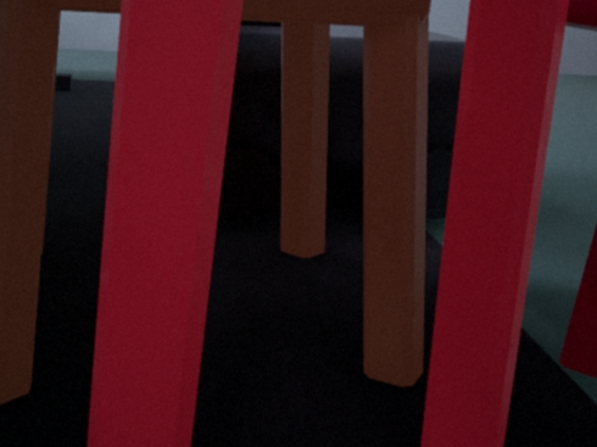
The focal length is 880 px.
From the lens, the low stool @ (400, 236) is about 73.0 centimetres away.
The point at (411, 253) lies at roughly 73.5 centimetres from the camera.
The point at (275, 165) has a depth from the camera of 115.2 centimetres.
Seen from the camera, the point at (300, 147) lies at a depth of 101.8 centimetres.
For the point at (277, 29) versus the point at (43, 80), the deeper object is the point at (277, 29).
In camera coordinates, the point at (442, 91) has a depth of 118.5 centimetres.
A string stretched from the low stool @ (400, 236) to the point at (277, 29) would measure 55.7 centimetres.
